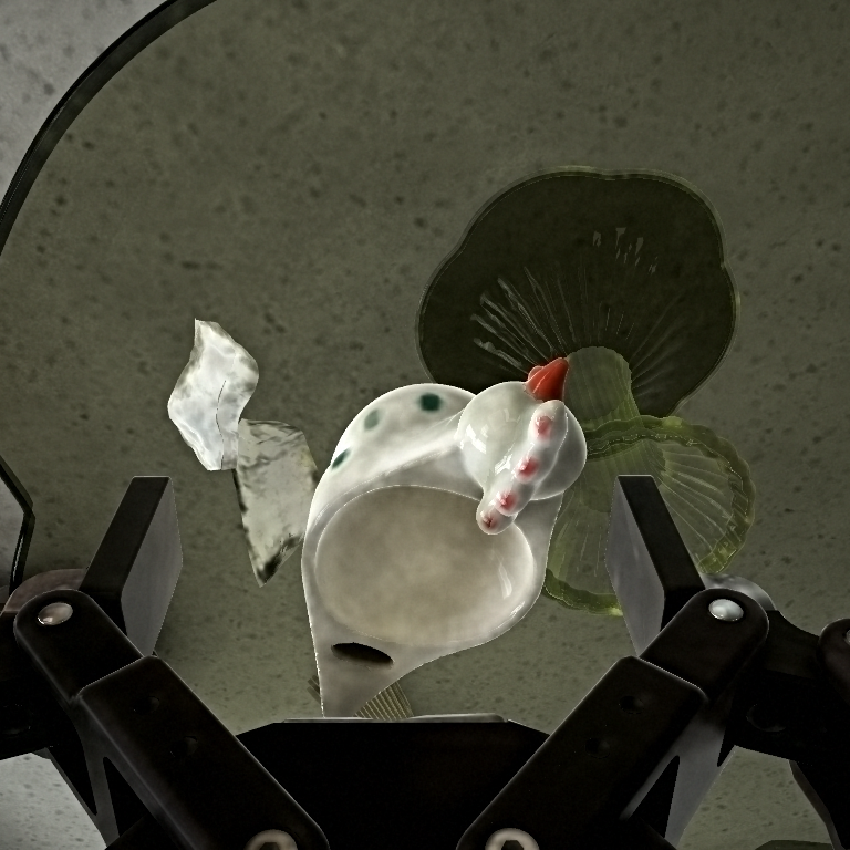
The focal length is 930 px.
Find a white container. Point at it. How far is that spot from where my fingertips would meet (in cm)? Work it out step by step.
Where the fingertips would meet: at (388, 483), depth ≈ 19.5 cm
White container: at (441, 472), depth ≈ 16.4 cm
Ahead = object depth - fingertip depth = 16.4 - 19.5 = -3.1 cm
Right of the fingertips ≈ 1.0 cm
Down from the fingertips ≈ -0.4 cm
Total distance = sqrt(ahead^2 + right^2 + down^2) = sqrt((-3.1)^2 + 1.0^2 + (-0.4)^2) = 3.3 cm
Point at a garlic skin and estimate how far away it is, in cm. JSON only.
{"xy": [272, 458], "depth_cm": 20.3}
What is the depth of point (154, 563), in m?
0.17
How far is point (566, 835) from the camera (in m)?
0.10
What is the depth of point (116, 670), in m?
0.13
